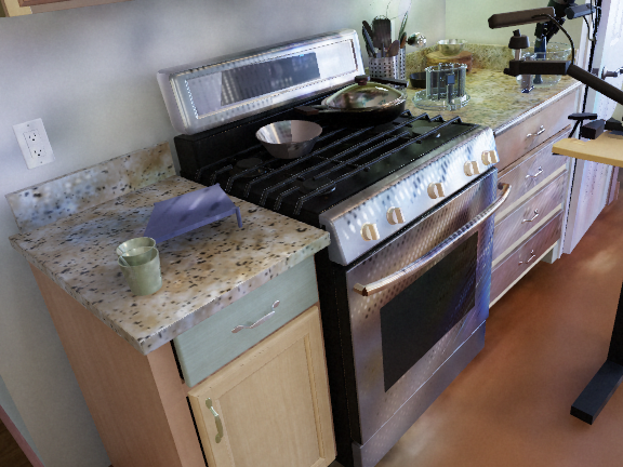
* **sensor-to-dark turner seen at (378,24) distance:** 6.3 feet
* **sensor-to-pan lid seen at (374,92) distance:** 5.5 feet
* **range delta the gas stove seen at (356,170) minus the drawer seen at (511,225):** -2.1 feet
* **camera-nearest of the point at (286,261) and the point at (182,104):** The point at (286,261)
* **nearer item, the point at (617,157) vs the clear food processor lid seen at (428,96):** The point at (617,157)
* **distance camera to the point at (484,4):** 7.5 feet
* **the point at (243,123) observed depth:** 5.3 feet
